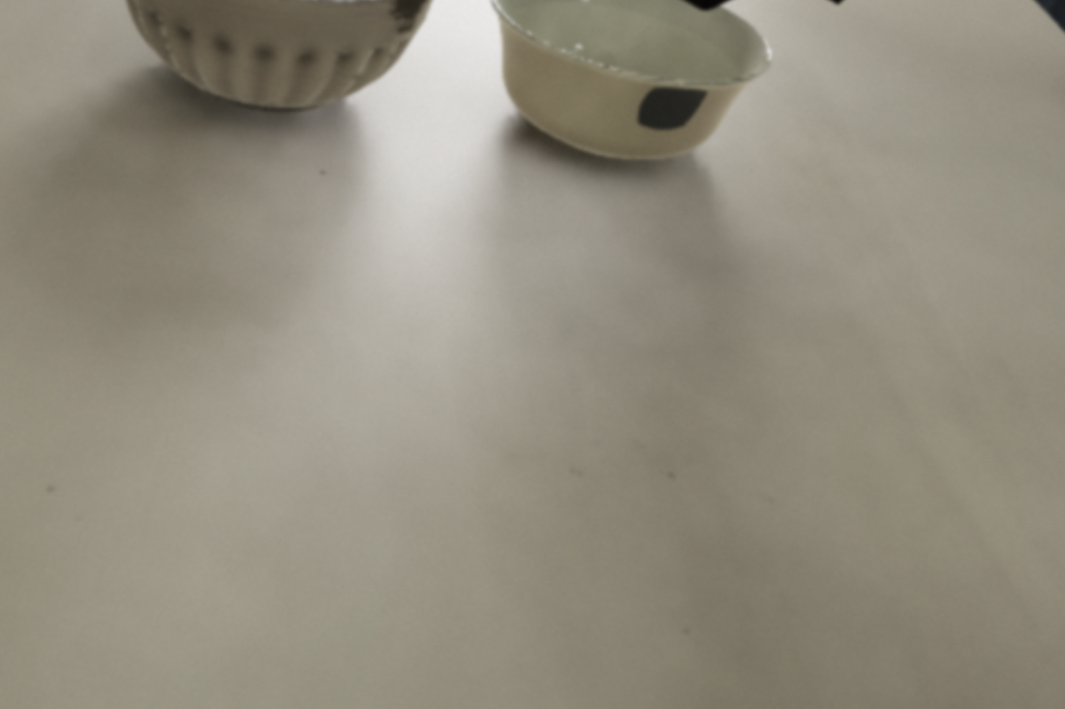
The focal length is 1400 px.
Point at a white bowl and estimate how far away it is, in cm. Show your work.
Position in the image: (598, 83)
Edges: (500, 38), (742, 92)
Span in pixels = √((742 − 500)² + (92 − 38)²) = 248 px
Physical span ≈ 10.6 cm
Distance = focal length × physical span / span in pixels = 1400 × 10.6 / 248 = 59.8 cm
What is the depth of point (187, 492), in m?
0.386
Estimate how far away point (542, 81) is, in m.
0.591
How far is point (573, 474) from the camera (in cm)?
42.5
